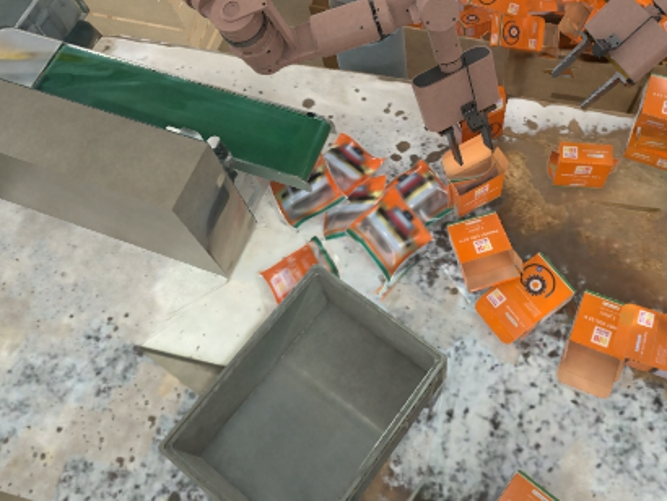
Before I do anything, I need to know how wide the orange box located at (475, 249) is.
=> 0.11 m.
What width must the gripper clear to close on the open orange box located at (592, 337)?
=> 0.09 m.
Depth reading at the grey machine housing?
=> 1.12 m.
longest dimension the open orange box located at (592, 337)
=> 0.18 m.
Compute the depth of the grey plastic crate located at (292, 431) in camera coordinates.
=> 1.23 m.
